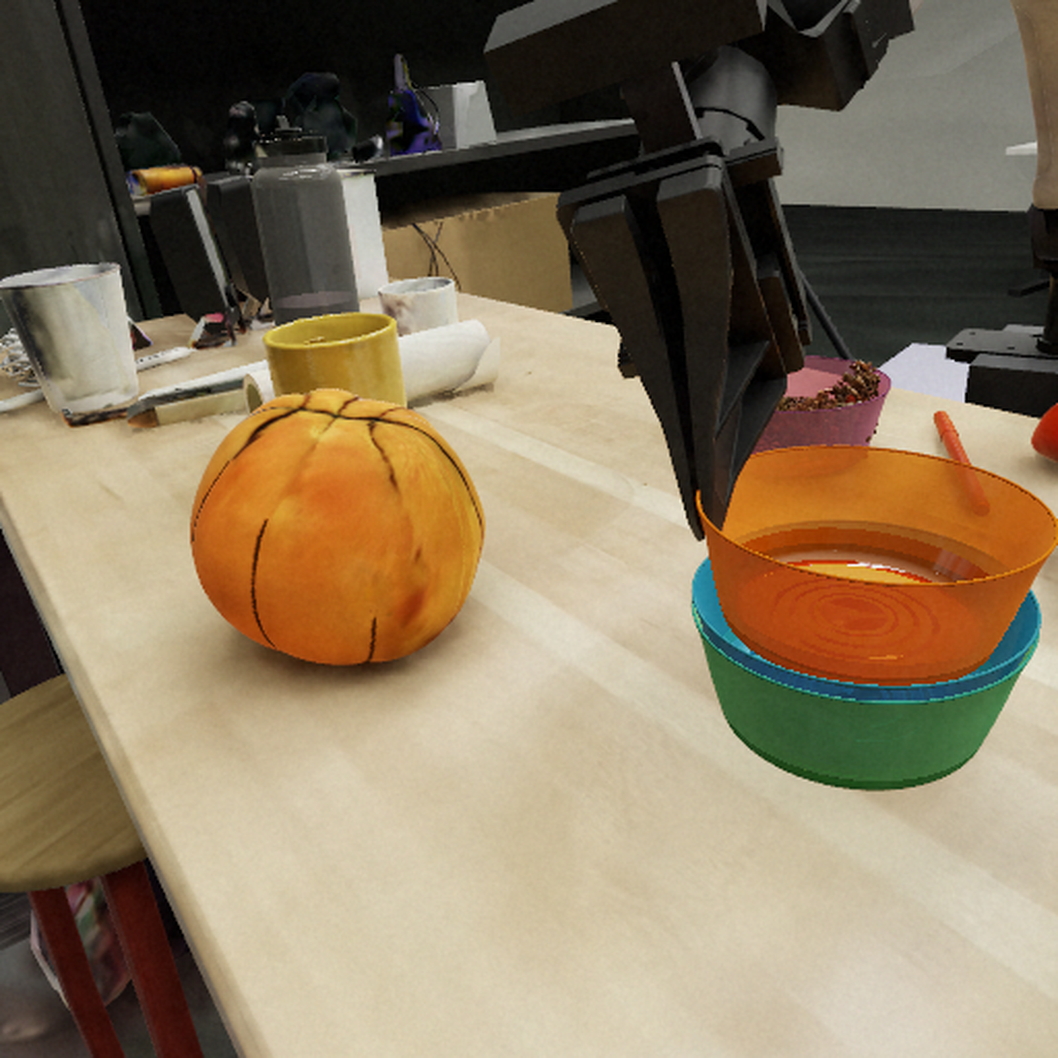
width (the orange pumpkin)	12.7 centimeters
line length the green bowl near x=924, y=732 to the orange pumpkin near x=284, y=515	25.0 centimeters
